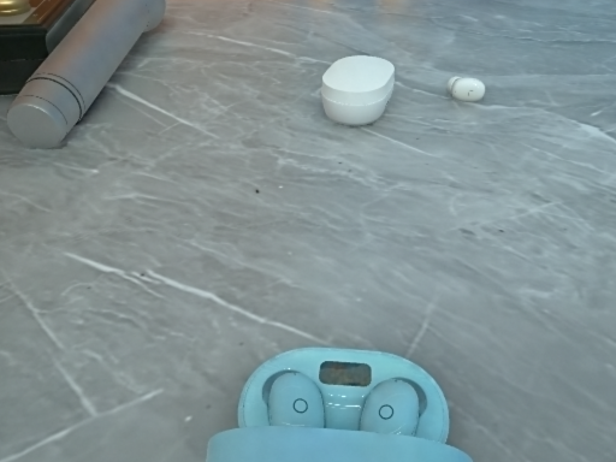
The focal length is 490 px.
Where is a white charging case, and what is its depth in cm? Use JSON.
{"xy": [362, 77], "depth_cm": 29.0}
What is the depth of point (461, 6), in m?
0.511
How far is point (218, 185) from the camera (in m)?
0.252
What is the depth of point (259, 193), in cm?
24.8
